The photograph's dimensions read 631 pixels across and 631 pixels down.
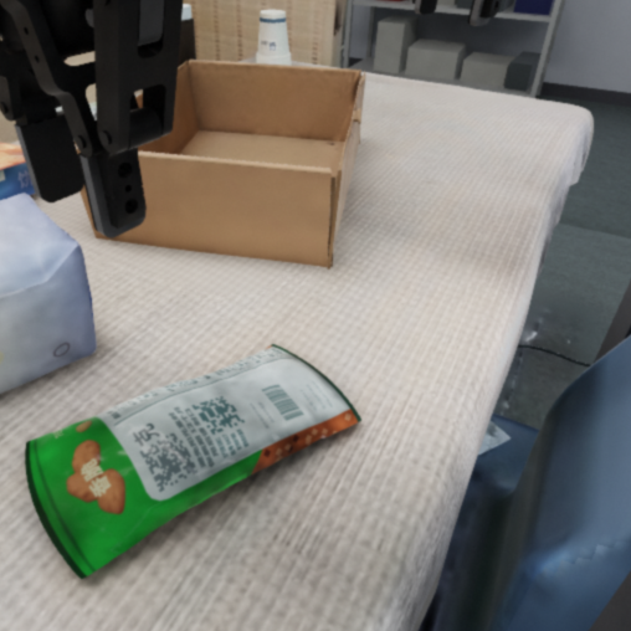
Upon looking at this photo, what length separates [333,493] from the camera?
0.35 meters

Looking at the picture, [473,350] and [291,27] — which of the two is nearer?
[473,350]

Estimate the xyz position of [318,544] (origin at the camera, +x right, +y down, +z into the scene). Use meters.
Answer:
(0.001, 0.129, 0.321)

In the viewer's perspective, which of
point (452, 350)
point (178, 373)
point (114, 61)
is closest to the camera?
point (114, 61)

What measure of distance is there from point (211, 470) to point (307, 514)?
63 millimetres

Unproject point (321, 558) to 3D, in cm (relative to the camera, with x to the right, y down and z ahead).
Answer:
(0.2, 13.3, 31.4)

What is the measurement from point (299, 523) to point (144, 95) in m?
0.25

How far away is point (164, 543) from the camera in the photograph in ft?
1.03

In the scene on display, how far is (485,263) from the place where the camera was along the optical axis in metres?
0.57

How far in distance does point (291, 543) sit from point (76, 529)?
11.8 centimetres

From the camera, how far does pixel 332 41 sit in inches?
49.15

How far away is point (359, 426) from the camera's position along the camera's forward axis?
390 mm

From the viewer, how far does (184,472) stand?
1.029 ft

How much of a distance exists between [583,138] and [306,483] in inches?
34.07

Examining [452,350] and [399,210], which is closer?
[452,350]

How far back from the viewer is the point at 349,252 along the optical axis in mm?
572

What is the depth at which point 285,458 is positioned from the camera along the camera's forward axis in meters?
0.36

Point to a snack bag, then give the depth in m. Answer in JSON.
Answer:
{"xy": [265, 393], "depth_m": 0.369}
